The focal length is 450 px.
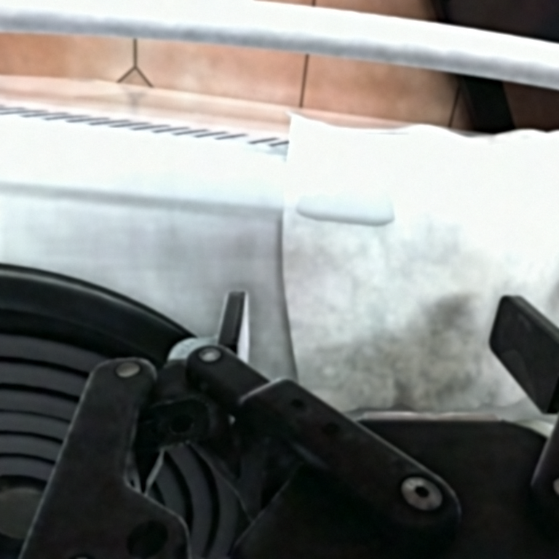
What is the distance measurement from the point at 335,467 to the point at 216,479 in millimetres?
146

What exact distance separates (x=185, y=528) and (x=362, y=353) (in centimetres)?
12.7

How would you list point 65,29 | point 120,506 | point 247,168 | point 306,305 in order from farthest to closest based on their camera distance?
1. point 65,29
2. point 306,305
3. point 247,168
4. point 120,506

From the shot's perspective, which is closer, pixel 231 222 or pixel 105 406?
pixel 105 406

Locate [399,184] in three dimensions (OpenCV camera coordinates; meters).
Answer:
(0.042, -0.033, 0.157)

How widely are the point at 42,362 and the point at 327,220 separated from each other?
0.14 meters

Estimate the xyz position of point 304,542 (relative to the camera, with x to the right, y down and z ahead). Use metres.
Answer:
(0.004, 0.040, 0.068)

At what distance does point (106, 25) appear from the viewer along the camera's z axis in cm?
19.1

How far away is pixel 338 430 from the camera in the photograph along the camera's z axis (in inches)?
3.16

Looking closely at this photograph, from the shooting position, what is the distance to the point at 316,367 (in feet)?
0.60

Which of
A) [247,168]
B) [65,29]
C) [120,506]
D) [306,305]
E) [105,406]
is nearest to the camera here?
[120,506]

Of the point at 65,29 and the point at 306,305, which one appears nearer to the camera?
the point at 306,305

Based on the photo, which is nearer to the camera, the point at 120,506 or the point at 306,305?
the point at 120,506

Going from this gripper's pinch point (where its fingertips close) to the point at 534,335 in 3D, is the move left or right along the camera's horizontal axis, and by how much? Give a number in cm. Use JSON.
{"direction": "right", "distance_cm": 4.5}

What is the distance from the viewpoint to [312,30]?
19.5 cm

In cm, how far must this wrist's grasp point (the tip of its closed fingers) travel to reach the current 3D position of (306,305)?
2.1

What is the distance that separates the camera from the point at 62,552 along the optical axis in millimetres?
63

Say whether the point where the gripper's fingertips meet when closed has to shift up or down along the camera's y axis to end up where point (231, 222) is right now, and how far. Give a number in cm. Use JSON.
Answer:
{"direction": "up", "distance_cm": 2.9}

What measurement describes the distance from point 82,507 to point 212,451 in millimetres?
44

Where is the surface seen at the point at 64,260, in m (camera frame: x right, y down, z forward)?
(-0.077, -0.007, 0.162)

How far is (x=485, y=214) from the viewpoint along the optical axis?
0.16 m

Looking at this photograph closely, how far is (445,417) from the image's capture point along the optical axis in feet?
0.32

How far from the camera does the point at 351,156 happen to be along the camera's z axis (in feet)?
0.51

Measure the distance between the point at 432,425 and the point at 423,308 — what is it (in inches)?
3.65

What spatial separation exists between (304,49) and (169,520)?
7.98 inches

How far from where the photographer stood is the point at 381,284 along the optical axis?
0.568 ft

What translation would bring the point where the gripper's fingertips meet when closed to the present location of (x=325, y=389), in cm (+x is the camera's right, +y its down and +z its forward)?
(-1.2, 3.7, 1.7)
